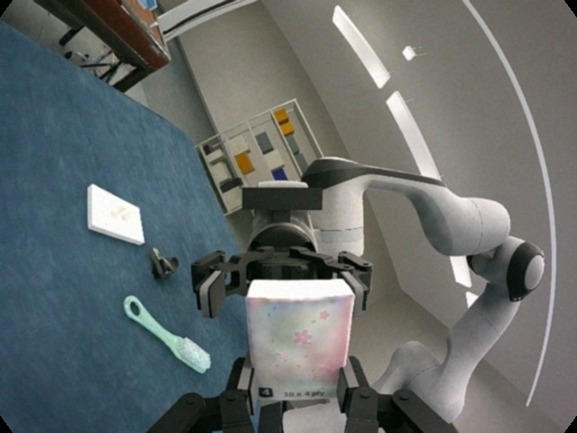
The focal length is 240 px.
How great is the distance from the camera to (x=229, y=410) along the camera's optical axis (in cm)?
7.8

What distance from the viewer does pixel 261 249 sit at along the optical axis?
0.700 feet

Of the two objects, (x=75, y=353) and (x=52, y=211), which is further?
(x=52, y=211)

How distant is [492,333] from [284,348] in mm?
513

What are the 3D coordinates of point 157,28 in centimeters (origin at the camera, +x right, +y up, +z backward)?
(-65.4, 93.7, -81.9)

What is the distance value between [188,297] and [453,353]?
53.4 cm

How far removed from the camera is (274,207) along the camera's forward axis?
268 millimetres

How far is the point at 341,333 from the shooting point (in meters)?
0.109

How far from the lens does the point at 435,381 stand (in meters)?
0.348

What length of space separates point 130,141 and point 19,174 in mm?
274

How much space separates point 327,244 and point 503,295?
1.319ft

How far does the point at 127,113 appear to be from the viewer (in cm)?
39.1

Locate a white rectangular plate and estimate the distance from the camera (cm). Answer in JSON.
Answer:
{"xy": [118, 222], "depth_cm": 26.1}

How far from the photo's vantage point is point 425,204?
354mm

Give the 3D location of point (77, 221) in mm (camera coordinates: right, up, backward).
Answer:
(-236, -6, -198)

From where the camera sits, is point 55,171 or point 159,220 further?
point 159,220

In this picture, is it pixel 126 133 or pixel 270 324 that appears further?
pixel 126 133

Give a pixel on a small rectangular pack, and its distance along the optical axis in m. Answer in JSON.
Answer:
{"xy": [300, 329], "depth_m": 0.108}

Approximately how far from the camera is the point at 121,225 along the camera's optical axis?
264mm
